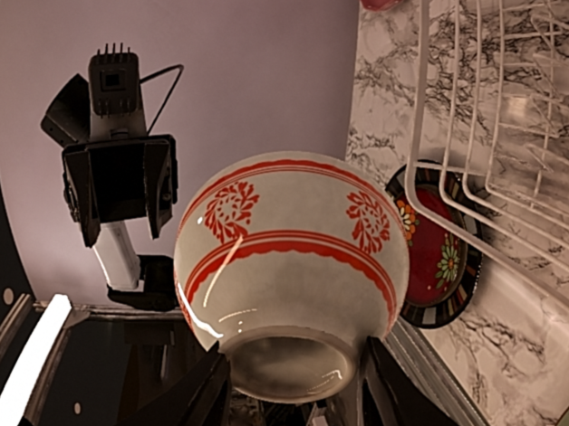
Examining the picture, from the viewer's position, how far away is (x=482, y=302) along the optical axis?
10.27 inches

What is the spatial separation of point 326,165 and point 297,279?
0.151 feet

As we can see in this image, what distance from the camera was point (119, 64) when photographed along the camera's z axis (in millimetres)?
151

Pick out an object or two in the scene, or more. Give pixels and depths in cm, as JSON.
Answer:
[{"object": "white wire dish rack", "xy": [412, 163], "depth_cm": 23.0}]

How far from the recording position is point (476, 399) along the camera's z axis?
0.240 m

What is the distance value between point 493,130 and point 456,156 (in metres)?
0.066

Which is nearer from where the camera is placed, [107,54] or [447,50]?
[107,54]

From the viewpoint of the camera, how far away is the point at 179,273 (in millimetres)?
104

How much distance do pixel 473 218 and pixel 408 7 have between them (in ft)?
1.141

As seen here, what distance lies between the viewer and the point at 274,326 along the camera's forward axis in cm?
7.5

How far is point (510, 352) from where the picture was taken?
210 millimetres

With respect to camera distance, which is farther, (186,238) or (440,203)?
(440,203)

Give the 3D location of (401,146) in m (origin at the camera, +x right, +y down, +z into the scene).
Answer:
(0.185, -0.106, 0.420)

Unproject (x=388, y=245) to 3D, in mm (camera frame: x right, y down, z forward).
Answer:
(37, 11, 96)

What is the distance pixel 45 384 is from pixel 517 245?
0.940 meters

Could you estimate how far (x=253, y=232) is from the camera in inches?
3.47

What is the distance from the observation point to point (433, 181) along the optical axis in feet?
1.064

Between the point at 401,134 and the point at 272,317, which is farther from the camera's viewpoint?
the point at 401,134
